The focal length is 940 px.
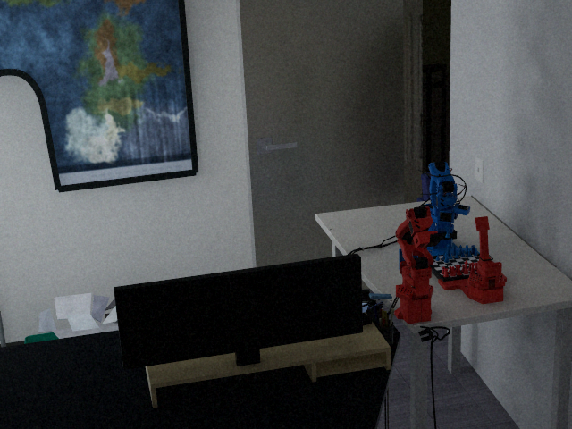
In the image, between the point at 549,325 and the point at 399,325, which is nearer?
the point at 549,325

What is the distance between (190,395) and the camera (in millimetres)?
2387

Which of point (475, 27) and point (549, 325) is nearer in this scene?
point (549, 325)

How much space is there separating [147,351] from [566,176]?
1.39 meters

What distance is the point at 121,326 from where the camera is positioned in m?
2.29

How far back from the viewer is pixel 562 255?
9.702 ft

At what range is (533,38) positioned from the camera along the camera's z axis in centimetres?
298.8

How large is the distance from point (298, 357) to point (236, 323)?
193 millimetres

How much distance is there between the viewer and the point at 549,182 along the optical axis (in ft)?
9.80

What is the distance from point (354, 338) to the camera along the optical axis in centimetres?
249.1

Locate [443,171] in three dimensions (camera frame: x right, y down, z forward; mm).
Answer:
(519, -143, 3103)

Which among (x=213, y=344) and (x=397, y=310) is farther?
(x=397, y=310)

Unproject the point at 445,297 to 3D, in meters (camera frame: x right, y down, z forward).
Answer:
(0.478, 0.248, 2.828)

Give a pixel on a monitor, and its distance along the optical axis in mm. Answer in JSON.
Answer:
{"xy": [284, 307], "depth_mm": 2378}

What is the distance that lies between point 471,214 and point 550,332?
1.868ft

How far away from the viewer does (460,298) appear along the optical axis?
2.81 meters

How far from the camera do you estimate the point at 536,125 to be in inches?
119.31

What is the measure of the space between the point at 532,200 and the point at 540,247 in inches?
6.15
